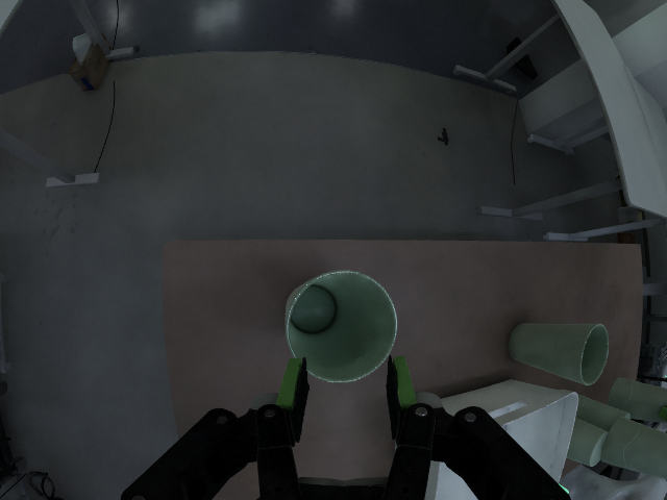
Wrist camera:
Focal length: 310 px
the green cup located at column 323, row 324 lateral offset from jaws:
3.0 centimetres left
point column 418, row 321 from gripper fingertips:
28.6 centimetres
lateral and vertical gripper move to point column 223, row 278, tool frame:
15.3 centimetres left, 2.5 centimetres down
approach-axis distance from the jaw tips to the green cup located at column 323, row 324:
21.1 centimetres
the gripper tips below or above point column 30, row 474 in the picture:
above
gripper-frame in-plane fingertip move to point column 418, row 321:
9.9 centimetres right, 10.1 centimetres down
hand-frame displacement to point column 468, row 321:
18.6 centimetres right, 11.4 centimetres down, 26.9 centimetres forward
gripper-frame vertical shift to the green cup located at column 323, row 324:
8.6 centimetres down
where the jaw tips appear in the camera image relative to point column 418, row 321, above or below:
below
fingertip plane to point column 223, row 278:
20.2 centimetres
